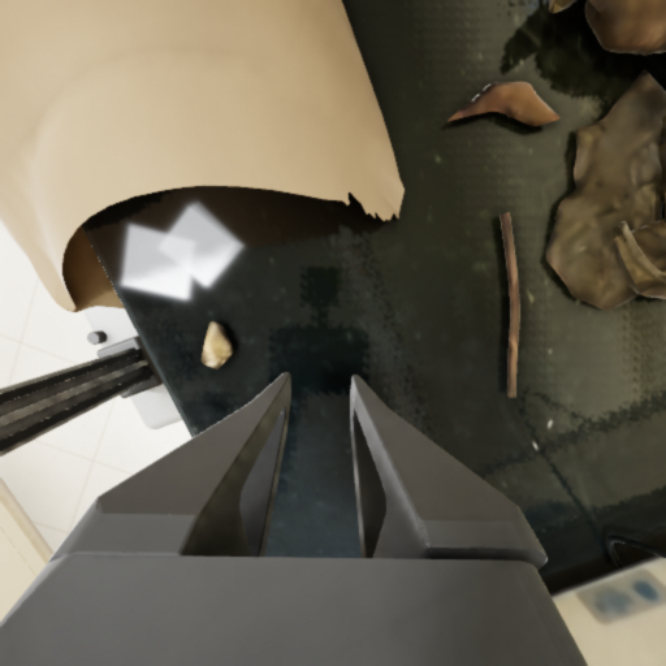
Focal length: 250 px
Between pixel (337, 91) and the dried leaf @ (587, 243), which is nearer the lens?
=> pixel (337, 91)
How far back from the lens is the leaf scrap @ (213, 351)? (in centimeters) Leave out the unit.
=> 13.8
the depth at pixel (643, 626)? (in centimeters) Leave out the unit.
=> 13.9
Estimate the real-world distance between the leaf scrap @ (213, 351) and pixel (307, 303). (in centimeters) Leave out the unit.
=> 5.7
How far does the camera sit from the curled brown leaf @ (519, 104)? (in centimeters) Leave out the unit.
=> 12.3
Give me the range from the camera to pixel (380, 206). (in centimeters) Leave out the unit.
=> 12.2
